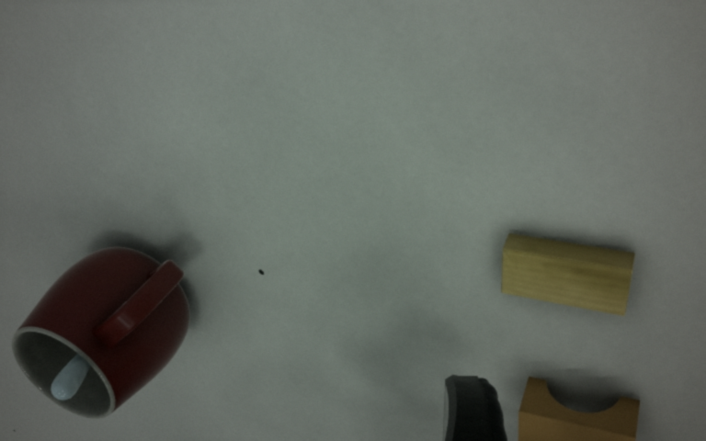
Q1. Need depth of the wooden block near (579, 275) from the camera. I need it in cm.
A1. 32.2 cm

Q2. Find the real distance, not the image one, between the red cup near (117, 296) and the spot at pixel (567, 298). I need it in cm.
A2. 26.3 cm

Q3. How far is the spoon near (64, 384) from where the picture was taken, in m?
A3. 0.371 m

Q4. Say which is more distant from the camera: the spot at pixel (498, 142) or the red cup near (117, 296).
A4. the red cup near (117, 296)

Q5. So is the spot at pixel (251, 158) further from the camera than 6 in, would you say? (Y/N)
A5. Y

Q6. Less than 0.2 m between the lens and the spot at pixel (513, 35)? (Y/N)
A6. N

